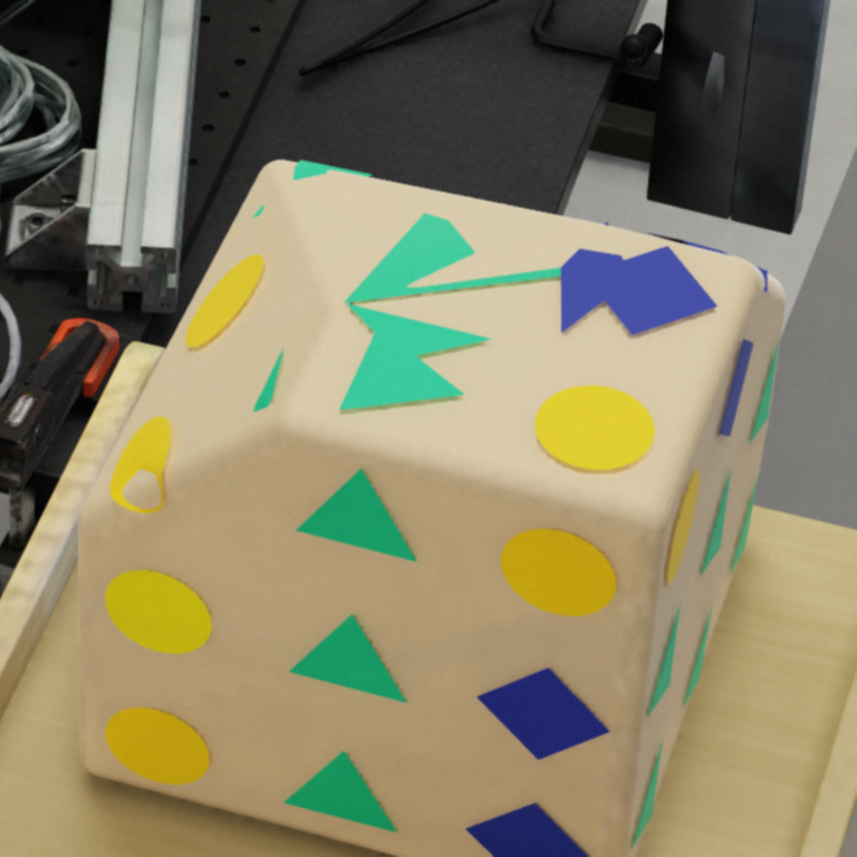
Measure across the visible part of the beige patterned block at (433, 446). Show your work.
Physical size ≈ 20.4 cm
Opposite edges: (330, 837), (499, 202)
Size in the image = sqrt((499 - 330)^2 + (837 - 202)^2) = 657 px
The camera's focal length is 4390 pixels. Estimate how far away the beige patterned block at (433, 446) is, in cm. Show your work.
Depth = focal length * physical size / size in the image = 4390 * 20.4 / 657 = 136.3 cm
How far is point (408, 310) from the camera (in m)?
1.286
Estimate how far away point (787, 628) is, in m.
1.444
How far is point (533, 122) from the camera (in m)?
2.084
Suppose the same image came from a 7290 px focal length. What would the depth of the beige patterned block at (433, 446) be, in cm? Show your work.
Depth = focal length * physical size / size in the image = 7290 * 20.4 / 657 = 226.4 cm
